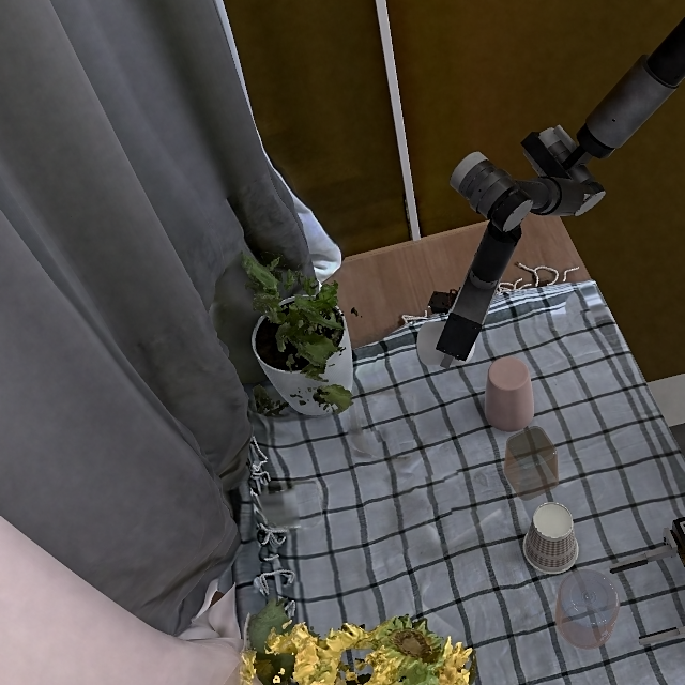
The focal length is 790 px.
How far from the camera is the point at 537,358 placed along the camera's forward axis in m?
1.266

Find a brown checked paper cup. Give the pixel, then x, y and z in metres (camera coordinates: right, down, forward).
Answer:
(556,522), at (0.274, 0.231, 1.008)

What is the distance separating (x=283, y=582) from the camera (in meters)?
1.112

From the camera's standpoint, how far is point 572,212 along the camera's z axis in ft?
3.675

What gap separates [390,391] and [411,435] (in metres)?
0.089

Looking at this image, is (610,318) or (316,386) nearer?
(316,386)

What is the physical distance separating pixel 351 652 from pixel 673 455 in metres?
0.533

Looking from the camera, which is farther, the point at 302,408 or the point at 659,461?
the point at 302,408

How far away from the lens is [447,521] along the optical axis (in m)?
1.132

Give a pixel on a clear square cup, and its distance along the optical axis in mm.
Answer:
[529, 452], 1071 mm

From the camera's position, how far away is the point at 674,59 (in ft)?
3.385

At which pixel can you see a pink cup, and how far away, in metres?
[512, 385], 1.120 metres

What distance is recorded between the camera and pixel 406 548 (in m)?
1.121

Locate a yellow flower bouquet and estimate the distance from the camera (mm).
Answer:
(275, 643), 845 mm

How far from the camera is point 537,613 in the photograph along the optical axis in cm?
103.5

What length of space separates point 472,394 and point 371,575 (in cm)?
32.9

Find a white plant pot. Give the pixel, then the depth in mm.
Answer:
(317, 354), 1097 mm

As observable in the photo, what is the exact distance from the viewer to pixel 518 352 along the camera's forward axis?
1279 millimetres

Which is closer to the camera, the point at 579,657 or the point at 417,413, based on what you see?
the point at 579,657

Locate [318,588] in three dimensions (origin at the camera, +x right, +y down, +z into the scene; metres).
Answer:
(-0.034, 0.346, 1.106)

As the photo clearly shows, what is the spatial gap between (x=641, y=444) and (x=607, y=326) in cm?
21.6

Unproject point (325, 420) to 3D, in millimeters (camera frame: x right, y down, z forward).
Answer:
(-27, 125, 1268)
